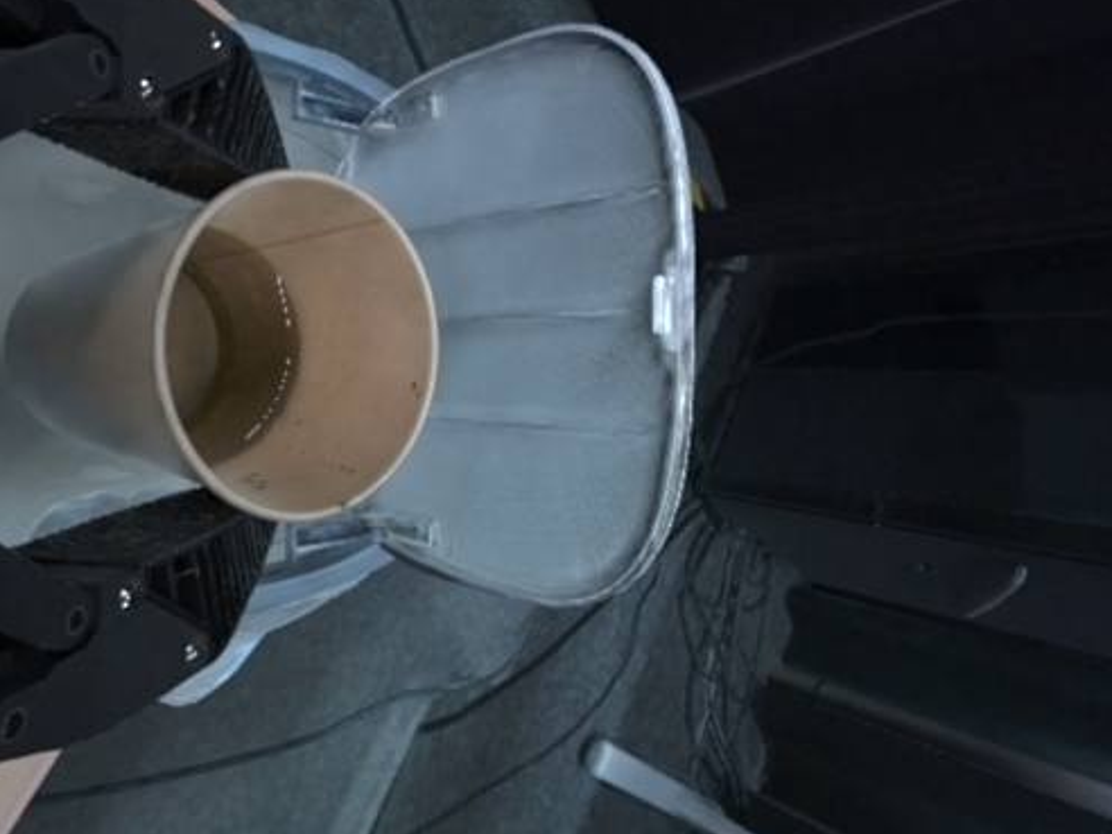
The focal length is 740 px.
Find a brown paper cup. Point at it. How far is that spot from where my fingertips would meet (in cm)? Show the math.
Where the fingertips would meet: at (286, 348), depth ≈ 19.7 cm
Brown paper cup: at (279, 292), depth ≈ 20.1 cm
Ahead = object depth − fingertip depth = 20.1 − 19.7 = 0.4 cm
Right of the fingertips ≈ -0.4 cm
Down from the fingertips ≈ -1.5 cm
Distance = √(ahead² + right² + down²) = √(0.4² + (-0.4)² + (-1.5)²) = 1.6 cm
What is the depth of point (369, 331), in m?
0.197
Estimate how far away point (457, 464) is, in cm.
24.2
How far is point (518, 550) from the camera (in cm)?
22.3
